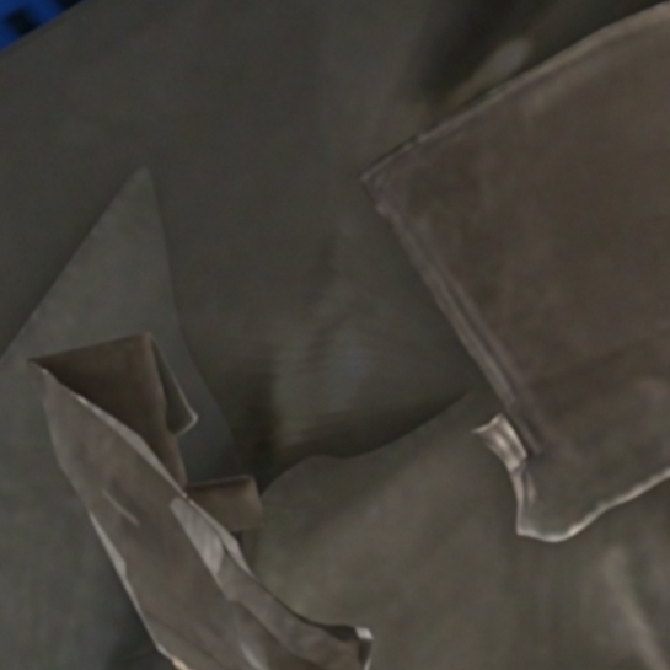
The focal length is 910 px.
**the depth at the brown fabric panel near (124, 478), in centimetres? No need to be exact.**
24 centimetres

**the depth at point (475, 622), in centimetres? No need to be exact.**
33 centimetres

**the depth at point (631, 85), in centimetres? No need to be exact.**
31 centimetres

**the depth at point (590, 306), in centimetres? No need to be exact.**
31 centimetres

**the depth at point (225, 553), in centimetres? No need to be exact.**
20 centimetres

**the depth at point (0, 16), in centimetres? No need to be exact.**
37 centimetres

